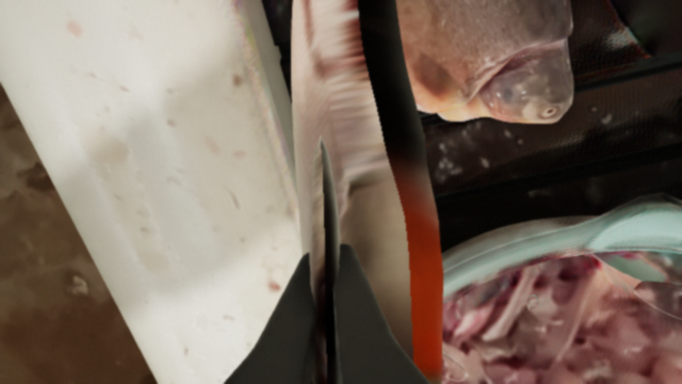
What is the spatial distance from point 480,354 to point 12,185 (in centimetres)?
125.4

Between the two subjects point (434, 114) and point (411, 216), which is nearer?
point (411, 216)

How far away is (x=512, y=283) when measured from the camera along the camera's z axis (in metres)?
0.591

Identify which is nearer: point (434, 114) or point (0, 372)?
point (434, 114)

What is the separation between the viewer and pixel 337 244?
11.6 cm

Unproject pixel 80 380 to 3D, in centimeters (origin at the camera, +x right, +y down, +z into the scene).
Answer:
(-69.1, 49.9, 181.9)

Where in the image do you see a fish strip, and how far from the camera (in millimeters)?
(670,300), 595 millimeters

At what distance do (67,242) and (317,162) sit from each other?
158.6 cm

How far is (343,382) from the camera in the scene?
0.274 feet

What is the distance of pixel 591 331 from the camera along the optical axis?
580 mm

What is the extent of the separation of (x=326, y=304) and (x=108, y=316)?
1731mm

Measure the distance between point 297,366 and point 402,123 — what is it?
0.098 m

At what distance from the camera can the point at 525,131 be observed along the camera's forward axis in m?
0.627

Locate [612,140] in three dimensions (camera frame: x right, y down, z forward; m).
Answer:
(0.251, -0.048, 0.634)

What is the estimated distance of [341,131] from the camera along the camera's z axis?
177 millimetres

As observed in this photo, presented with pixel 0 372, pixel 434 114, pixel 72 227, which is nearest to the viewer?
pixel 434 114

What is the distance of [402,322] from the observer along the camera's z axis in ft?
0.468

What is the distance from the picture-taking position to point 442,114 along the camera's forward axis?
0.608 meters
